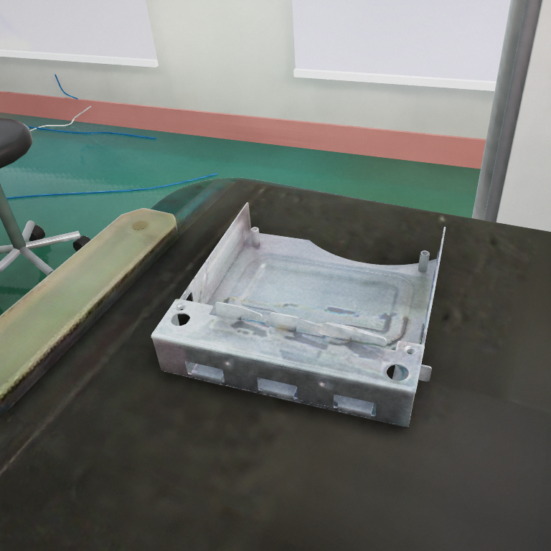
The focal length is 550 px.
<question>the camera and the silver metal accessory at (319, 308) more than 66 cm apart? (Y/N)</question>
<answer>N</answer>
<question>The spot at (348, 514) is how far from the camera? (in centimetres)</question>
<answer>19.0</answer>
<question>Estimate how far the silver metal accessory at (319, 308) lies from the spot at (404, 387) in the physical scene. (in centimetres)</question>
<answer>7.8</answer>
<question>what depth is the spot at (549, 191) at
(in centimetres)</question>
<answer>69.3</answer>
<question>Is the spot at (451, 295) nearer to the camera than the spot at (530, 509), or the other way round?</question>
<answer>spot at (530, 509)</answer>
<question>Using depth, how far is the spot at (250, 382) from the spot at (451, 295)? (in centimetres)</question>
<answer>11.3</answer>
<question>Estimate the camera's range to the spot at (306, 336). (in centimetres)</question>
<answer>22.6</answer>
